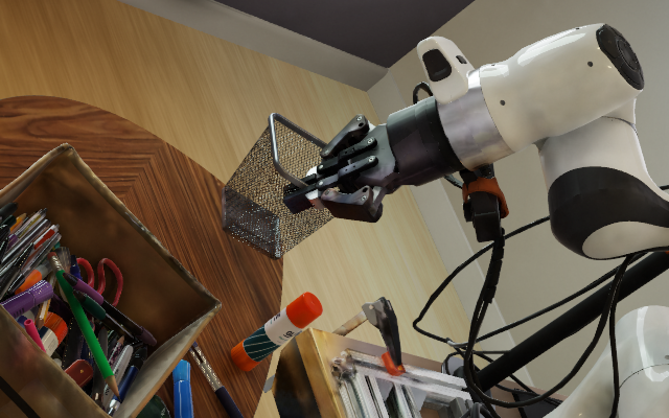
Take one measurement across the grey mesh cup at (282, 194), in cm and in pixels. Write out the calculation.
True size ~ 13.1 cm
Opposite edges: (249, 246), (319, 139)
Size in pixels = sqrt((319 - 249)**2 + (246 - 139)**2) = 128 px
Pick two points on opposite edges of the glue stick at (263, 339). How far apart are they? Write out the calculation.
True size ~ 2.7 cm
Opposite edges: (256, 330), (273, 352)
Size in pixels = sqrt((273 - 256)**2 + (352 - 330)**2) = 28 px
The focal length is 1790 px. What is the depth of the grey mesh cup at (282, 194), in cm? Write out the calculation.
Depth = focal length * true size / size in pixels = 1790 * 13.1 / 128 = 183.2 cm
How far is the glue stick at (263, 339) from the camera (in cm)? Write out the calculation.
Depth = focal length * true size / size in pixels = 1790 * 2.7 / 28 = 172.6 cm
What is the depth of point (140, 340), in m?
1.59
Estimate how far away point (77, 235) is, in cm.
159.9
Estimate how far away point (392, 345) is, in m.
2.36
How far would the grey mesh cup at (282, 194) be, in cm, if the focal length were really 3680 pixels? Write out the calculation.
Depth = focal length * true size / size in pixels = 3680 * 13.1 / 128 = 376.6 cm
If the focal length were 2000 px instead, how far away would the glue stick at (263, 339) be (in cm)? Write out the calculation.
Depth = focal length * true size / size in pixels = 2000 * 2.7 / 28 = 192.9 cm
